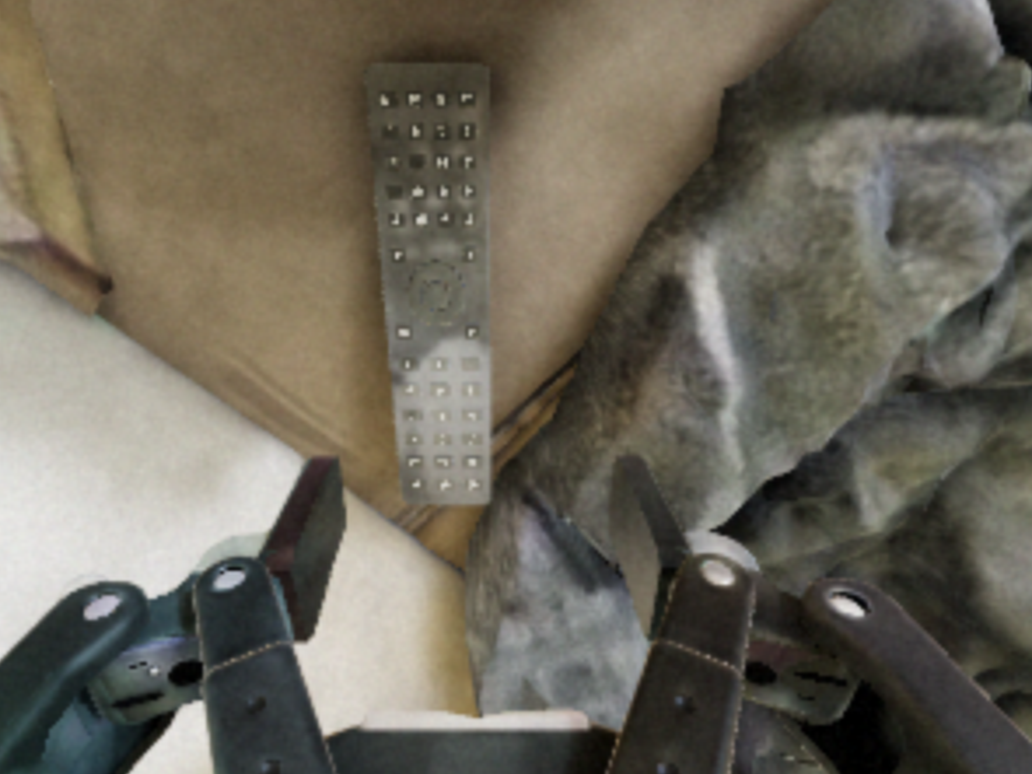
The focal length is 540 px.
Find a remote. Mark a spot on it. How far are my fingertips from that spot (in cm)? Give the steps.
Where the fingertips would meet: at (476, 473), depth ≈ 14.3 cm
Remote: at (421, 110), depth ≈ 19.3 cm
Forward = object depth − fingertip depth = 19.3 − 14.3 = 5.0 cm
Right of the fingertips ≈ -2.0 cm
Down from the fingertips ≈ -12.3 cm
Distance = √(forward² + right² + down²) = √(5.0² + (-2.0)² + (-12.3)²) = 13.4 cm
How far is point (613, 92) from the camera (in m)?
0.211
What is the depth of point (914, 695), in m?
0.071
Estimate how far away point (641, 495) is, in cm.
11.5
